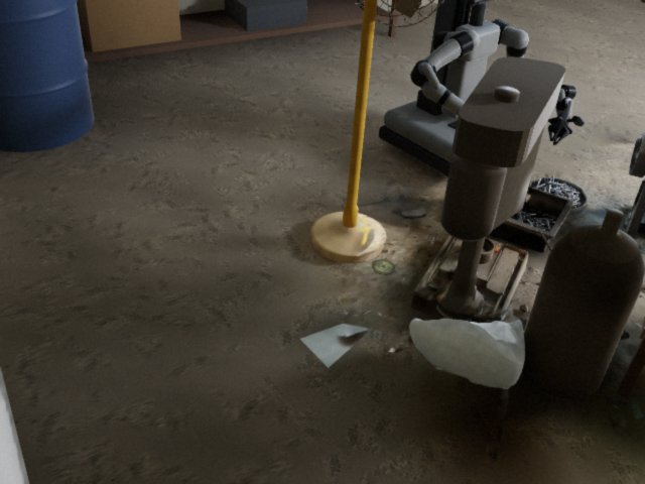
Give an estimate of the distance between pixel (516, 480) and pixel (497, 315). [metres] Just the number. 0.61
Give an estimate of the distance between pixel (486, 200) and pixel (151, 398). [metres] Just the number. 1.14
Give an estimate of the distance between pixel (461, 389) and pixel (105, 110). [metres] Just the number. 2.35
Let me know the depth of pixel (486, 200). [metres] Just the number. 1.89
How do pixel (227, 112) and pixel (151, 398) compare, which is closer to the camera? pixel (151, 398)
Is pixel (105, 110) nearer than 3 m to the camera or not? No
